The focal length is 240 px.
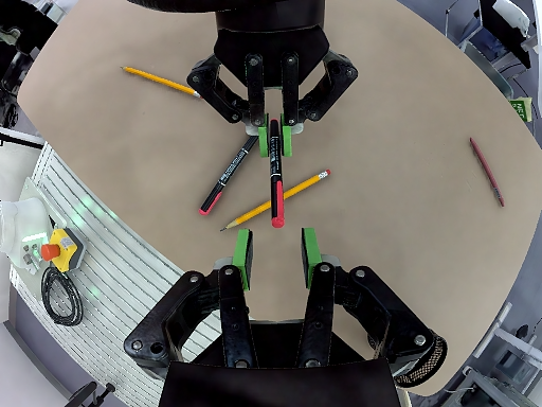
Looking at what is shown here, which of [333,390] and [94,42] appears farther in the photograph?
[94,42]

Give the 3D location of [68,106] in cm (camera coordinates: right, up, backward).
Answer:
(-38.4, 18.3, -32.0)

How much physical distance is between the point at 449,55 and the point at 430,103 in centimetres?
13.5

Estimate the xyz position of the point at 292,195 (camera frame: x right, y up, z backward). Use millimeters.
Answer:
(28, 10, -312)

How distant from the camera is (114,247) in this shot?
0.455m

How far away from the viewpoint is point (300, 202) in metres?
0.311

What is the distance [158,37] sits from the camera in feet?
1.031

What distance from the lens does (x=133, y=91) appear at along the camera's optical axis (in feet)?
1.037

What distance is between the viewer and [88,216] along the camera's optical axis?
1.500 ft

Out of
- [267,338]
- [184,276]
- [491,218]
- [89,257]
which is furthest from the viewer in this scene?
[89,257]

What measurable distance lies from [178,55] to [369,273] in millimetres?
388

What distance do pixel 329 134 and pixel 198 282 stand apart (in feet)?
0.856

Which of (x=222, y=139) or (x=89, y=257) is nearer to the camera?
(x=222, y=139)

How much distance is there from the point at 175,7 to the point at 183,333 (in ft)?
0.606

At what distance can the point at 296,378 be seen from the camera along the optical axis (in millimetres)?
43

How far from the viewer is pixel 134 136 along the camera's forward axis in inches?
12.47

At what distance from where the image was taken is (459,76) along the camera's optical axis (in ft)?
0.988

